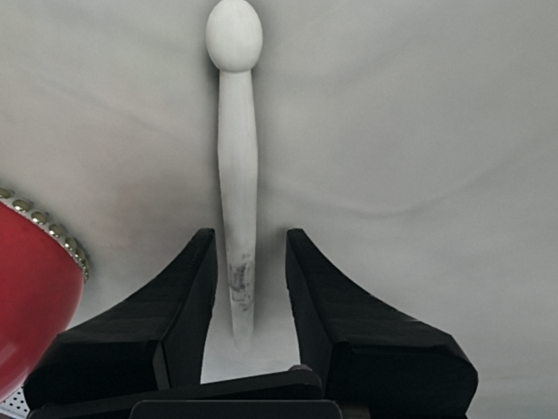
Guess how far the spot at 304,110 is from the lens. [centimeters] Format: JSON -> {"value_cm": 9.4}
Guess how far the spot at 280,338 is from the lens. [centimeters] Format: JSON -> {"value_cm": 23.2}
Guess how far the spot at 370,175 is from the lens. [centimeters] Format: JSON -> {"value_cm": 10.8}
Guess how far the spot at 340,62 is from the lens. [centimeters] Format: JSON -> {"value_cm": 8.2}
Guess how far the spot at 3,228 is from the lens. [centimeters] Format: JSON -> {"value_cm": 15.1}
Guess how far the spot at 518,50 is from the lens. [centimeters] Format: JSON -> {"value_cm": 7.3}
